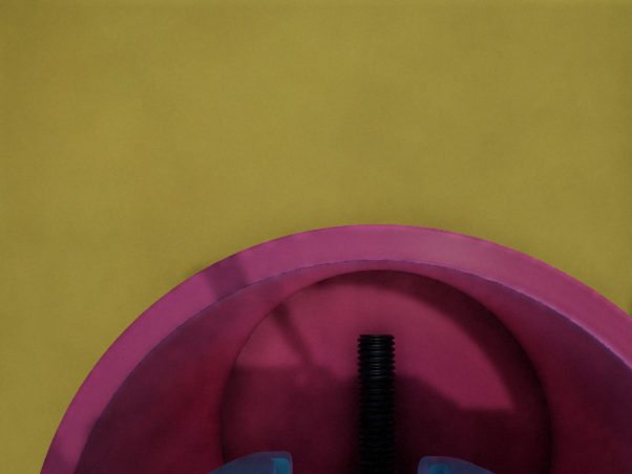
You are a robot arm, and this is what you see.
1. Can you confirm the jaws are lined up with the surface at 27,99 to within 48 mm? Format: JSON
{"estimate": false}
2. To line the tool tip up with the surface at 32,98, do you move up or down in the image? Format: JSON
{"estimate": "up"}
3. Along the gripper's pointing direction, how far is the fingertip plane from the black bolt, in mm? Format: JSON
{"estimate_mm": 18}
